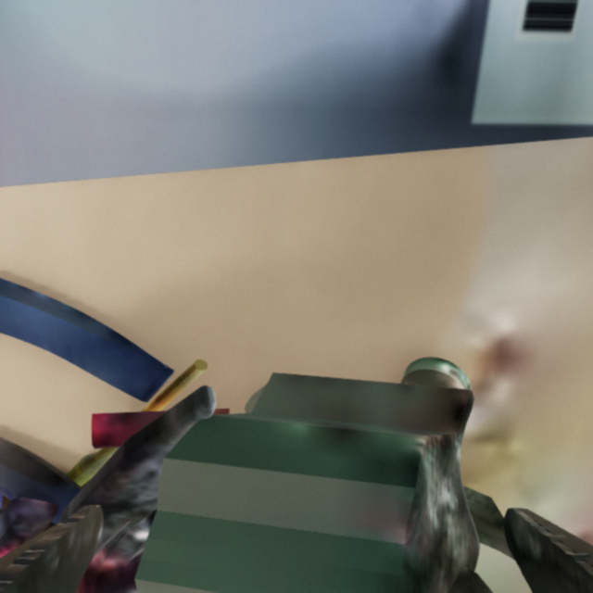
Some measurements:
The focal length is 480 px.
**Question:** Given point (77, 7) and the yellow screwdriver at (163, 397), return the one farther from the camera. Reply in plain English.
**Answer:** The yellow screwdriver at (163, 397) sits farther back.

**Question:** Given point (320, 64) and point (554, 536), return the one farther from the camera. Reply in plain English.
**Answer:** Point (320, 64) sits farther back.

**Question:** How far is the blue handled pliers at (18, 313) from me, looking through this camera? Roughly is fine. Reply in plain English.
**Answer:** Depth: 12 centimetres.

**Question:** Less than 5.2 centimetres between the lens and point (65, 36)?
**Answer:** No

